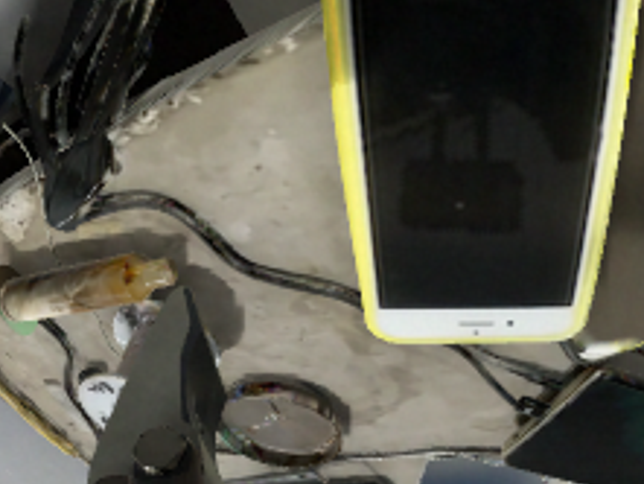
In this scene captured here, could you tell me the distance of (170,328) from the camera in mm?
107

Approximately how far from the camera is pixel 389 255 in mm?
173

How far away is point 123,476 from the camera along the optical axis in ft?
0.269

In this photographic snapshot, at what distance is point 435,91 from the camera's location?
0.452 ft

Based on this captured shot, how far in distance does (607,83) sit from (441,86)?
41mm

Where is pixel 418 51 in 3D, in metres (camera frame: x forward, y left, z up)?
(0.132, -0.022, 0.045)

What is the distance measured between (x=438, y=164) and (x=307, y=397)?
144 mm

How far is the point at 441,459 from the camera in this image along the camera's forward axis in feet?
0.926

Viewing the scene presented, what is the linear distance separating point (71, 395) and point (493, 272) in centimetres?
23.8

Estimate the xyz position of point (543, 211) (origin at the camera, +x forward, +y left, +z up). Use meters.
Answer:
(0.154, -0.061, 0.008)

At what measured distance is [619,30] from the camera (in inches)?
4.65

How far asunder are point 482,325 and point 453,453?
11.9 cm

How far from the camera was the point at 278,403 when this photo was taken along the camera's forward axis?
269 mm

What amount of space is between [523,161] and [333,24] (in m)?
0.060

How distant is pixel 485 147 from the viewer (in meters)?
0.145

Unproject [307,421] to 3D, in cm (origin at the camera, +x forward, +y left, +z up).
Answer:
(27.5, 0.9, -8.5)

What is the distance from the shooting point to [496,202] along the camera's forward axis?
15.5cm
